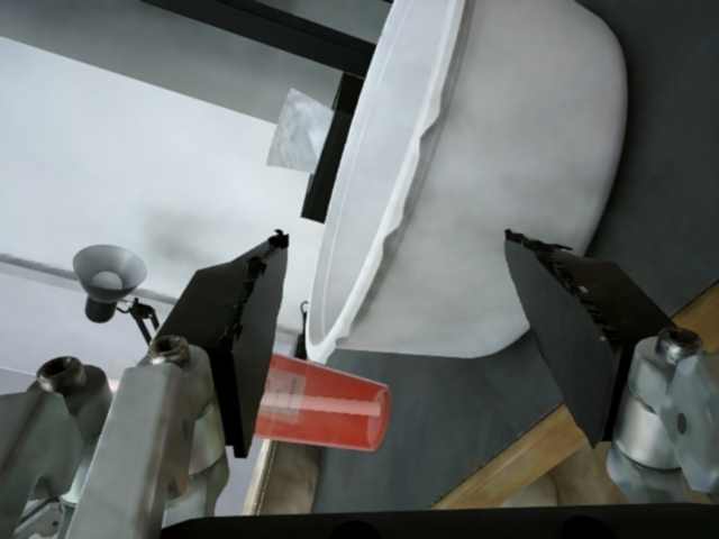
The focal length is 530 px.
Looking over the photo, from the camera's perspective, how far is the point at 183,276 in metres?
1.188

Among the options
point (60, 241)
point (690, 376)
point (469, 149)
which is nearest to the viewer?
point (690, 376)

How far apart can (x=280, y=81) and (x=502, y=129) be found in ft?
2.907

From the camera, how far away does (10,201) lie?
1066 mm

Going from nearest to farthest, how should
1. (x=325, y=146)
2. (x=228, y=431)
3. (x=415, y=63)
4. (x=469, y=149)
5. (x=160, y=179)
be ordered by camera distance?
(x=228, y=431)
(x=469, y=149)
(x=415, y=63)
(x=325, y=146)
(x=160, y=179)

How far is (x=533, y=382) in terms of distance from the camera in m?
0.238

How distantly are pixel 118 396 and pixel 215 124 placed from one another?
3.017ft

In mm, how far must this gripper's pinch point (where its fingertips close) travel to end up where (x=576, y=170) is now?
106

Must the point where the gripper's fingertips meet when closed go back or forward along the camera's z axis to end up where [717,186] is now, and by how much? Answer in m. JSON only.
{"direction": "forward", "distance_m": 0.030}

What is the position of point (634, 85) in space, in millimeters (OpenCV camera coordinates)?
(116, -78, 225)

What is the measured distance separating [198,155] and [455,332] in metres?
0.825

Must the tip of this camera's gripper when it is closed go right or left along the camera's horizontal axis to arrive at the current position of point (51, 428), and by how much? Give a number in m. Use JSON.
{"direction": "left", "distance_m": 0.042}

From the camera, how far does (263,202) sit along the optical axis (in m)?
1.023

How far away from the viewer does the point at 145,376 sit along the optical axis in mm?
59

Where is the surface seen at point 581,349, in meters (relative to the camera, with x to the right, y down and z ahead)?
(0.035, 0.013, 0.085)

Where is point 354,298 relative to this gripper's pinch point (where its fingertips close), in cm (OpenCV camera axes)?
(-1.1, 1.9, 6.9)

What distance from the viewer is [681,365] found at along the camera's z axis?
6.3cm

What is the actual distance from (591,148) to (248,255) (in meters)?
0.154

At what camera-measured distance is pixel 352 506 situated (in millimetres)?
459

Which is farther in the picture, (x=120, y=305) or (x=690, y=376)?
(x=120, y=305)

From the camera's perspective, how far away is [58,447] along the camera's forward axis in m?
0.059

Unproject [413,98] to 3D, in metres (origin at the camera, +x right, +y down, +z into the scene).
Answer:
(0.039, -0.121, 0.377)

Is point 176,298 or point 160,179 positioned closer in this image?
point 160,179

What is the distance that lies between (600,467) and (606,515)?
1.375m

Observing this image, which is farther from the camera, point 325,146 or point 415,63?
point 325,146

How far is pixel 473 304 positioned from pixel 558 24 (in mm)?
117

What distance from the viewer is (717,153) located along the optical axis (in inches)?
6.71
